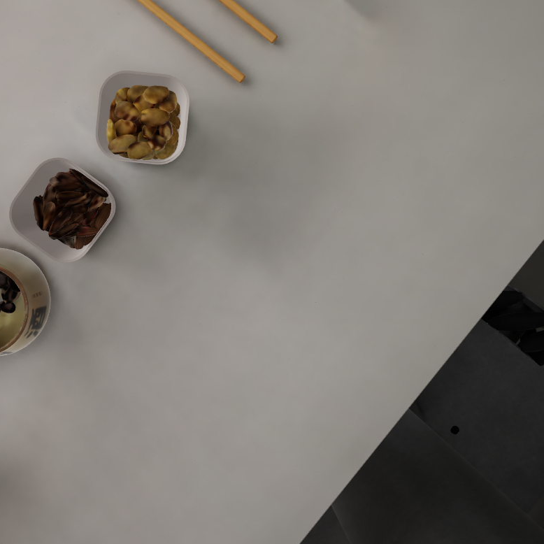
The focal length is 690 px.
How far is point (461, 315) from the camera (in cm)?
54.5
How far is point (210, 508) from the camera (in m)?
0.544
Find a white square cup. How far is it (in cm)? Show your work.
Pixel: (17, 221)
Endpoints: (25, 183), (98, 237)
Span in the image = √((98 − 25)² + (237 − 183)²) = 91 px
Physical span ≈ 6.4 cm
Distance from the camera = focal length × physical span / span in the image = 690 × 6.4 / 91 = 48.5 cm
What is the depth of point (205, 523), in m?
0.544
